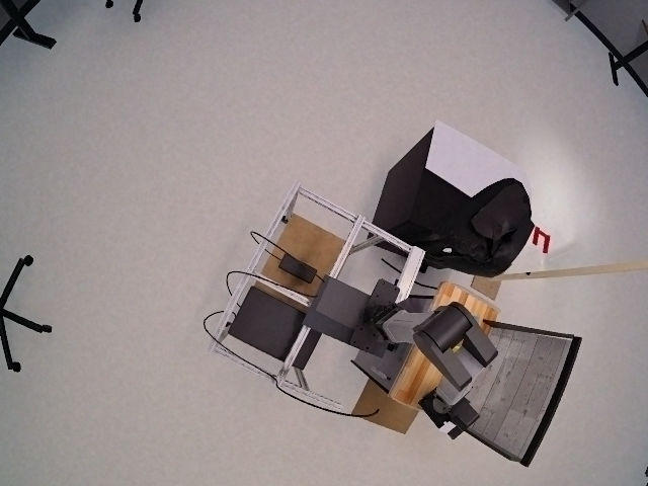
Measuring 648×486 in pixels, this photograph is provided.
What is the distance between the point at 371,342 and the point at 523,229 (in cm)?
70.8

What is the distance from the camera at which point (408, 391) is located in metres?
0.87

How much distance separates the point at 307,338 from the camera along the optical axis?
90.9 centimetres

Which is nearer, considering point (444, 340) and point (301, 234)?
point (444, 340)

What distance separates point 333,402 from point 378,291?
35.1 cm

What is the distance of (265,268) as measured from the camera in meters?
1.21

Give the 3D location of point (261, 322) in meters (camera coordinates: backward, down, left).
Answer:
(-0.895, 0.229, 0.180)

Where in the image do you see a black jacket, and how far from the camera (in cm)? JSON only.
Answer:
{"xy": [487, 235], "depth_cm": 96.6}

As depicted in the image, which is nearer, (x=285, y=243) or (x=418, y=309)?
(x=418, y=309)

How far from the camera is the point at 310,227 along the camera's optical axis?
126.4cm

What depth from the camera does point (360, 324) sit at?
0.84 m

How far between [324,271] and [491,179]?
73.7 cm

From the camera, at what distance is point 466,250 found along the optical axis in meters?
0.97

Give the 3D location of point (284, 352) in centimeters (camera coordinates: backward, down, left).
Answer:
(-89.2, 32.0, 11.7)

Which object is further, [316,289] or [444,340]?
[316,289]

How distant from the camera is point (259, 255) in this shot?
2.805ft

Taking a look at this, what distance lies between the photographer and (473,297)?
37.15 inches

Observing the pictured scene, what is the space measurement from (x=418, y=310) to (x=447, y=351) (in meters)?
0.59
